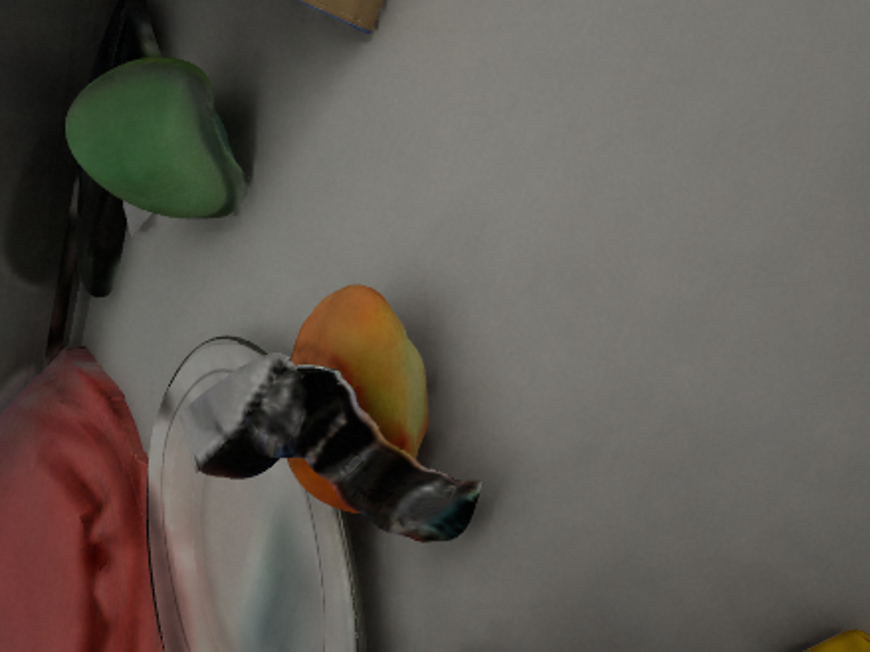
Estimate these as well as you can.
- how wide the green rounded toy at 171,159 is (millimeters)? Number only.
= 58
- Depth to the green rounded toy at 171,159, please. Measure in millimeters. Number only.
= 230
